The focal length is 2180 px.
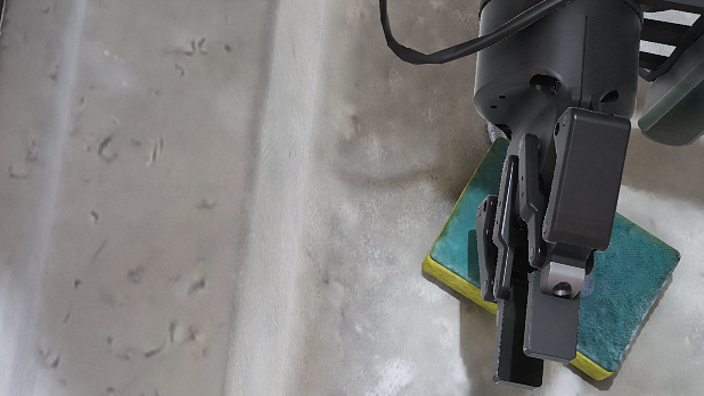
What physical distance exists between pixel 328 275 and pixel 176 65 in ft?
0.503

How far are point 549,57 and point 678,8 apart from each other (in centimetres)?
7.3

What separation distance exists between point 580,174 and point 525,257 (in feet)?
0.281

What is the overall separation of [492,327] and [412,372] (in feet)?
0.163

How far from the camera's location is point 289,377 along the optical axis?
1.038 meters

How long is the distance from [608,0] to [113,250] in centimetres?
25.3

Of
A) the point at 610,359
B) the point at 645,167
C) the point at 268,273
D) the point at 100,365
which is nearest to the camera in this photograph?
the point at 100,365

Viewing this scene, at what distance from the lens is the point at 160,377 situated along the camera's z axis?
36.35 inches

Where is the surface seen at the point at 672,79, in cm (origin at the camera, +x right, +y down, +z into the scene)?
(15.3, -5.7, 104.4)

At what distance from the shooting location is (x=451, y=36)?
113.8cm

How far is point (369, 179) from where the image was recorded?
1095mm

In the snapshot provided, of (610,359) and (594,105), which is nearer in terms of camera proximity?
(594,105)

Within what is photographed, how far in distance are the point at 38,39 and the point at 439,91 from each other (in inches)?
10.32

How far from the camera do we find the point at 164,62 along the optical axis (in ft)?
3.184

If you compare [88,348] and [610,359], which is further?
[610,359]

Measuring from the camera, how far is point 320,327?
1.060 meters

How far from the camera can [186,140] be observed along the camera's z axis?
96.2cm

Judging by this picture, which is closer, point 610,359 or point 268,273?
point 268,273

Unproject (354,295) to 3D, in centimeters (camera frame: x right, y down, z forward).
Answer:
(0.1, 4.8, 107.2)

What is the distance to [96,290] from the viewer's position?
0.926 m

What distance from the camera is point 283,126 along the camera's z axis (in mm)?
1018

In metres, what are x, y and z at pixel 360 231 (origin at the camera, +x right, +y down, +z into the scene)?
(0.004, 0.017, 1.084)

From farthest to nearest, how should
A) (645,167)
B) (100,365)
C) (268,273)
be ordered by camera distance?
(645,167), (268,273), (100,365)
